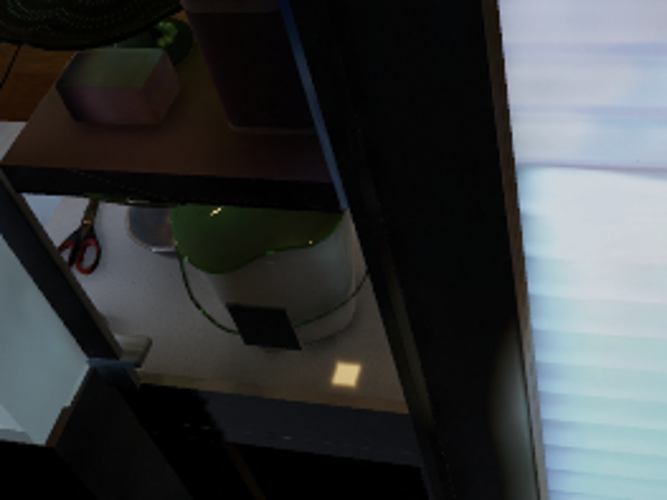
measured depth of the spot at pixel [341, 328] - 1.53 m
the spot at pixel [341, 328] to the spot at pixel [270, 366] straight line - 0.12 m
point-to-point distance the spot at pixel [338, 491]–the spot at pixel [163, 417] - 0.31 m
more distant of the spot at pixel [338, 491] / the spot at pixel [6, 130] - The spot at pixel [6, 130]
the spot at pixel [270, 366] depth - 1.52 m
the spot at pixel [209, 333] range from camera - 1.59 m
